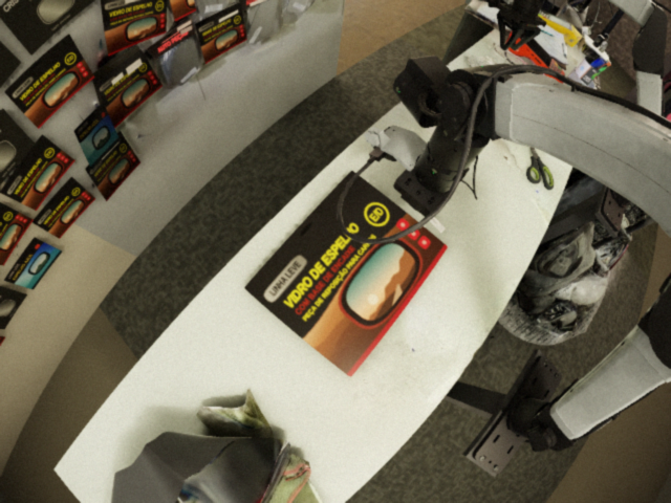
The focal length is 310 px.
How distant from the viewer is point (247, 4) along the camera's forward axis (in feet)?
3.094

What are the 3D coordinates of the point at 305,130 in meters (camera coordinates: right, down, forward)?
(-0.188, -0.763, 1.867)

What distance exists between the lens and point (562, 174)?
0.545m

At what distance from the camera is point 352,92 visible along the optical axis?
6.503ft

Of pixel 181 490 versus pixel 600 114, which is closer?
pixel 600 114

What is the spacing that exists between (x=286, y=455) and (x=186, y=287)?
4.659 ft

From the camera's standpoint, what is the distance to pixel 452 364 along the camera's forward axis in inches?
16.92

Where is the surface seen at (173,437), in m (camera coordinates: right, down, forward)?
(-0.204, 0.234, 0.309)

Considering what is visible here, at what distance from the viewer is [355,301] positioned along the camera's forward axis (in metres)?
0.424

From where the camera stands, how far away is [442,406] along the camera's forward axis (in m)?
1.516

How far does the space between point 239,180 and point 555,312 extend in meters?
1.917

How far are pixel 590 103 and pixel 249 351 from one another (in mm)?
463

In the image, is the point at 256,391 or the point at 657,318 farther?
the point at 256,391

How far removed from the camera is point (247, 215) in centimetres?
169.6

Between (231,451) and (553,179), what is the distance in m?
0.724

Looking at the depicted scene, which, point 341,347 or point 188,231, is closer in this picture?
point 341,347

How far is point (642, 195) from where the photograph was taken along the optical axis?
0.413ft
